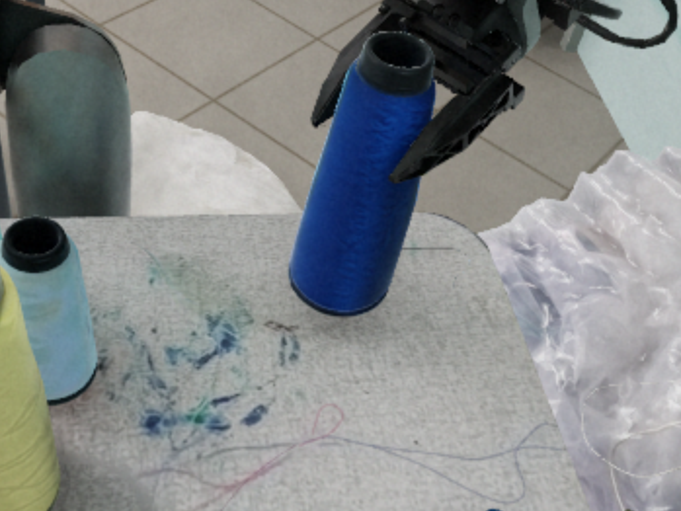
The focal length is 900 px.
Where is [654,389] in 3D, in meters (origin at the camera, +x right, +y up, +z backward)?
(0.407, -0.173, -1.169)

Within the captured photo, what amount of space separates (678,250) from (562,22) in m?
0.797

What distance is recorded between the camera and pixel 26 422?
1.253 ft

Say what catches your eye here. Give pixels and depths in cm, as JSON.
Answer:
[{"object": "blue thread cone", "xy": [375, 94], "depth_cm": 43.6}]

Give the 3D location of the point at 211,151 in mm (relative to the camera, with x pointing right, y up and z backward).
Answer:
(-217, 176, -1526)

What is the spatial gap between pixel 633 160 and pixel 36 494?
3.286 ft

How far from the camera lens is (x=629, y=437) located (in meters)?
1.163

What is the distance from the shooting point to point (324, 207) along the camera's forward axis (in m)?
0.486

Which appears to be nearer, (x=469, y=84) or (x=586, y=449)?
(x=469, y=84)

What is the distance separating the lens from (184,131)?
154.4 centimetres

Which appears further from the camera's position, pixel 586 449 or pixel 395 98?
pixel 586 449

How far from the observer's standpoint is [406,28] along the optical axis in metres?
0.485

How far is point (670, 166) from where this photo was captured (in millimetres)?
1245

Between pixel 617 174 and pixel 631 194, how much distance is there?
0.034 metres

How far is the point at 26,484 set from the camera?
40.5 centimetres

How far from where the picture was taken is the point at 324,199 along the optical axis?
484 mm

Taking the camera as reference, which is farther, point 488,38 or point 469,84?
point 469,84

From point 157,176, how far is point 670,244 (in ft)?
2.524
